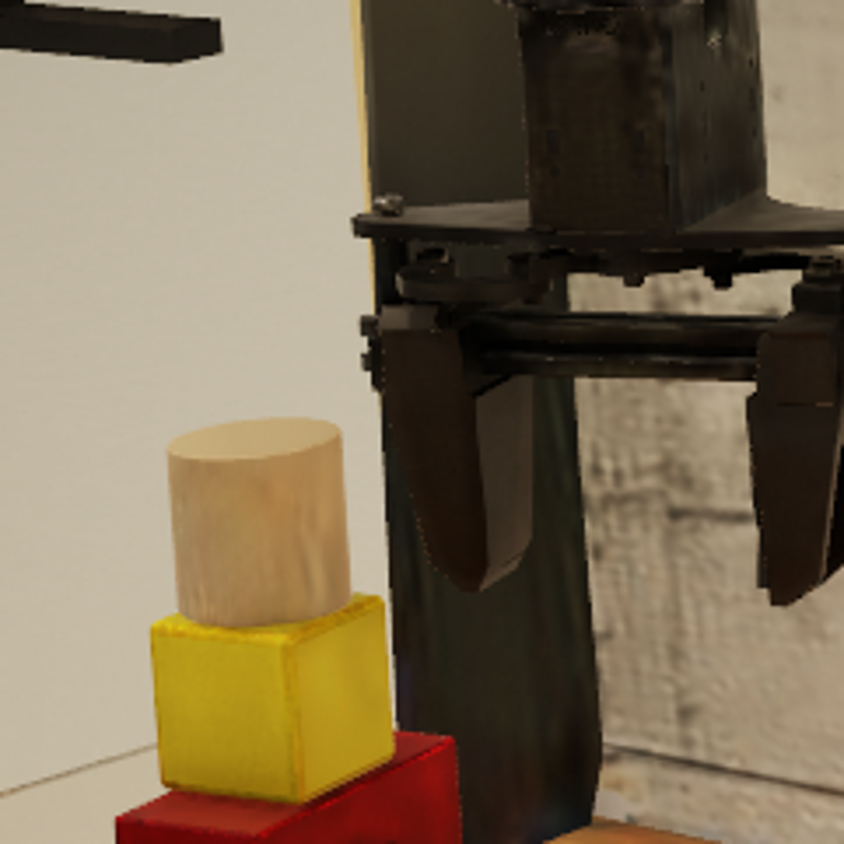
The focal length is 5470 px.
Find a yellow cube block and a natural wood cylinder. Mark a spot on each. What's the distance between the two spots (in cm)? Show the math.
Yellow cube block: pixel (323, 688), depth ≈ 90.2 cm
Natural wood cylinder: pixel (257, 520), depth ≈ 89.6 cm
Gap across the image ≈ 3.0 cm
Depth gap = 90.2 - 89.6 = 0.6 cm
Distance = √(gap across the image² + depth gap²) = √(3.0² + 0.6²) = 3.1 cm
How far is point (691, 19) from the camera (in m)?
0.937
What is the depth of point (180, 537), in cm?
90.3
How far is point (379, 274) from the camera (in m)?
0.961
